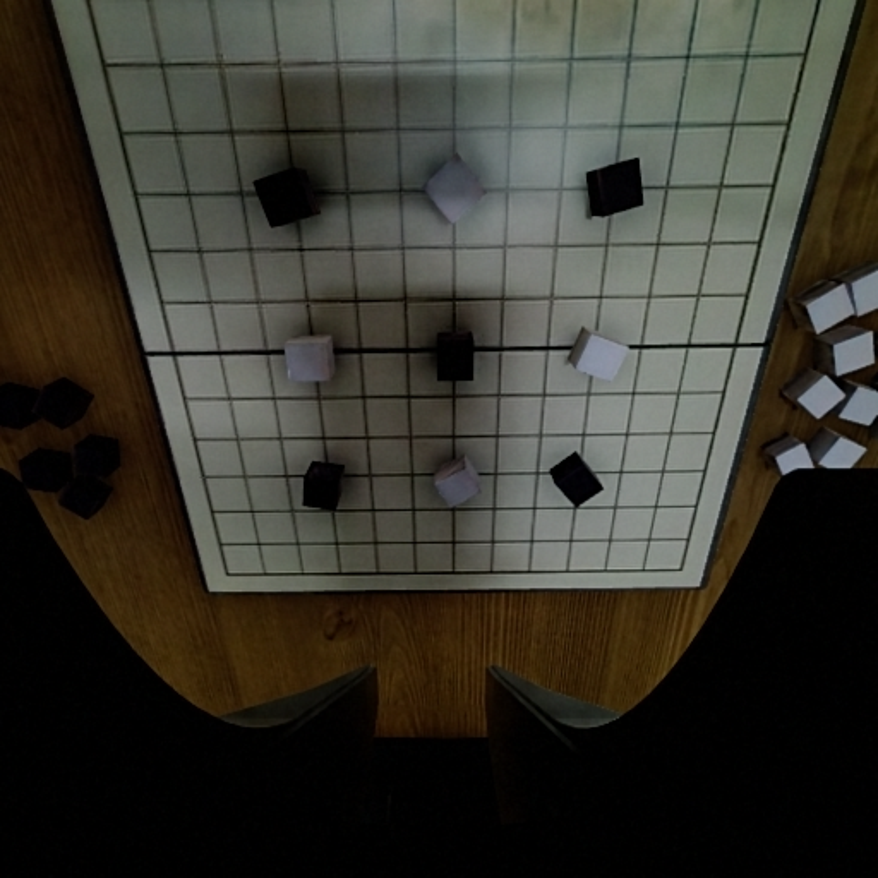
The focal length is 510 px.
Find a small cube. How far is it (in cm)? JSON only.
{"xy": [460, 187], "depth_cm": 12.4}
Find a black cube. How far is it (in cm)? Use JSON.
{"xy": [66, 400], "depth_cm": 16.4}
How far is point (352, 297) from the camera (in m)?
0.14
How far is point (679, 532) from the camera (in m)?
0.18
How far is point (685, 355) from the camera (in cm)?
15.2
